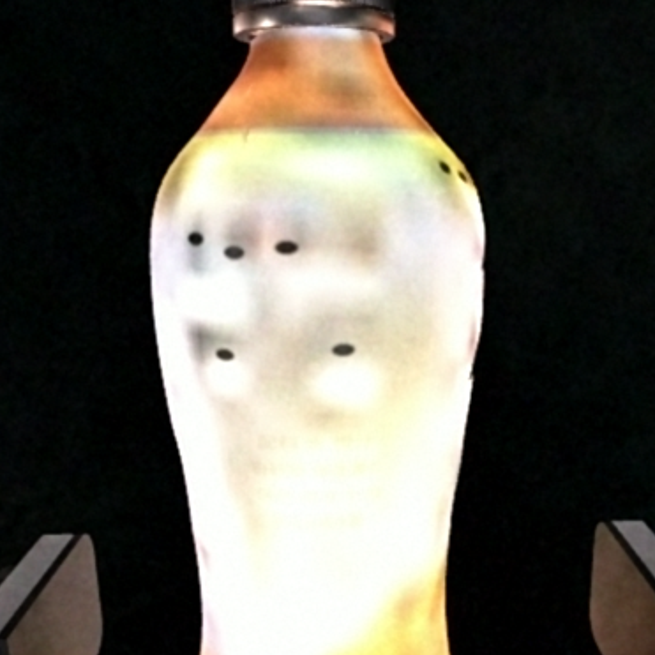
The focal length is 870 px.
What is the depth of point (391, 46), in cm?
19.9
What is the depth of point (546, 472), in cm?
23.1
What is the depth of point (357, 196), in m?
0.147
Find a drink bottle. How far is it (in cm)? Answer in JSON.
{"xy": [357, 256], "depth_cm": 14.8}
